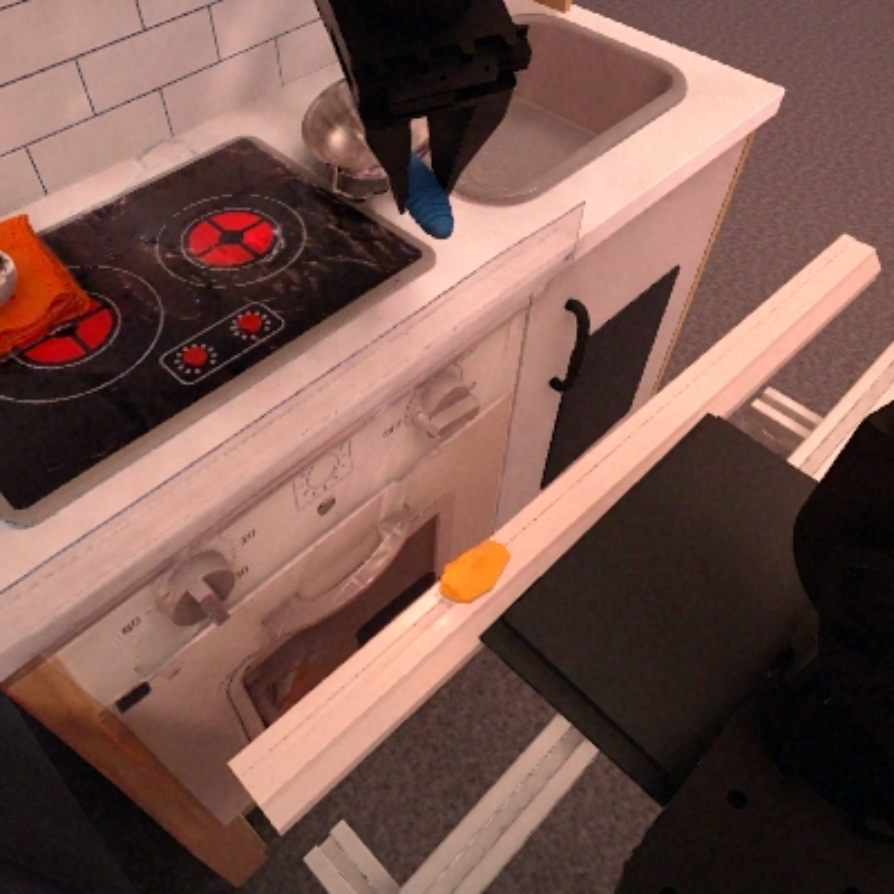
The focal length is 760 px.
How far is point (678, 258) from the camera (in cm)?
64.9
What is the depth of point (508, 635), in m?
0.310
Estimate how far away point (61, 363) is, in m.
0.406
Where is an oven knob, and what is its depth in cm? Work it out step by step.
Pixel: (197, 593)
Endpoints: (158, 585), (232, 589)
Apparent size = sqrt((232 - 158)^2 + (589 - 585)^2) = 74 px
True size ≈ 4.0 cm
Depth = focal length * true size / apparent size = 760 * 4.0 / 74 = 41.1 cm
